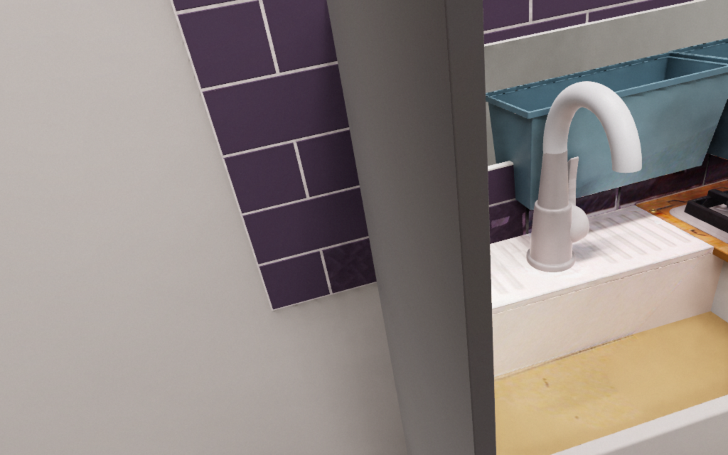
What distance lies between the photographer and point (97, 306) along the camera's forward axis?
49.0 centimetres

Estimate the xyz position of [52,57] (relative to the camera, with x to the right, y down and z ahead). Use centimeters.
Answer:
(-26.3, -14.4, 38.2)

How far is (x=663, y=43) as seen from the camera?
1767 mm

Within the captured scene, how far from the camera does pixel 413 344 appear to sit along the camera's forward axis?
0.41 metres

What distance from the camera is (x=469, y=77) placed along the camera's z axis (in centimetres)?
17.8

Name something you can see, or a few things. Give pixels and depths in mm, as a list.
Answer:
- faucet (553, 178): 458 mm

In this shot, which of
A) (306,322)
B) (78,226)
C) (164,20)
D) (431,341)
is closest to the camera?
(431,341)

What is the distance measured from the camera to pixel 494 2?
44.0cm

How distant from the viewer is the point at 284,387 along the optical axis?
60.2 centimetres

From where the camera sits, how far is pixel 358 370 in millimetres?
619

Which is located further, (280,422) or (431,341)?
(280,422)

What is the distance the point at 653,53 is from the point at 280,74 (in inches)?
74.74

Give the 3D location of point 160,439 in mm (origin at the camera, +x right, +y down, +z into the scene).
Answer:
(-267, 278, 593)

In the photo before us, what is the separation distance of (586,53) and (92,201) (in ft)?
5.92

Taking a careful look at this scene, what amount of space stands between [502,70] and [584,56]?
1.095 feet

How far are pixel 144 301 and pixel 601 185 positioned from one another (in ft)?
1.75

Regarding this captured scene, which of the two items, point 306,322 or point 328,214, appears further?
point 306,322

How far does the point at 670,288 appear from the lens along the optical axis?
1.665 feet
